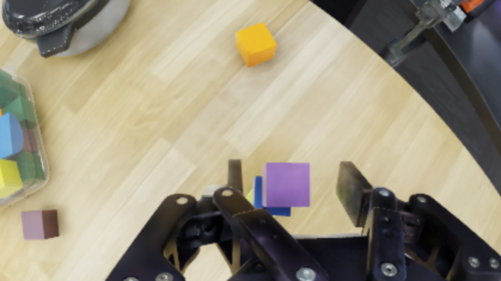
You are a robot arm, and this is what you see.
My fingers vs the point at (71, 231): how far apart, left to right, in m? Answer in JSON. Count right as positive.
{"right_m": -0.180}
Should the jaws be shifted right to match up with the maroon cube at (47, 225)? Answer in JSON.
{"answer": false}
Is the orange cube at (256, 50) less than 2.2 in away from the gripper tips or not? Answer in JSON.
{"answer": false}
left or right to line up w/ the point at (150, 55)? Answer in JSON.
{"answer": "left"}
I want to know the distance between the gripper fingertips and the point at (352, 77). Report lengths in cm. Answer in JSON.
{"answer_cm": 14.0}
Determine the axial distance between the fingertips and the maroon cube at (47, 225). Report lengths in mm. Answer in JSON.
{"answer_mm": 23}
